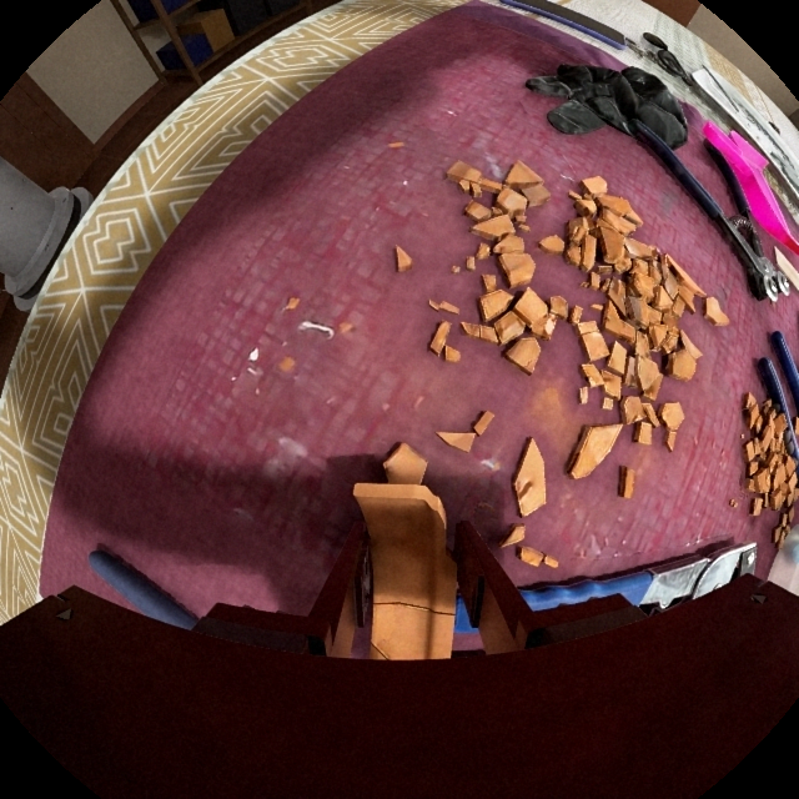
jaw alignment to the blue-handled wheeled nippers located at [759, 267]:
27 cm right, 16 cm up
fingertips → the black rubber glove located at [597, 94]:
34 cm
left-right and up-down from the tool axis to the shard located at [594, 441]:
8 cm right, 4 cm up
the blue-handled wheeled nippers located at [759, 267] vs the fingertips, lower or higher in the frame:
higher
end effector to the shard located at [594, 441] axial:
1 cm
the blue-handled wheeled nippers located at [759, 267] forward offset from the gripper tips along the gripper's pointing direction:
2 cm
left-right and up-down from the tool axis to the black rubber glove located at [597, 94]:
15 cm right, 30 cm up
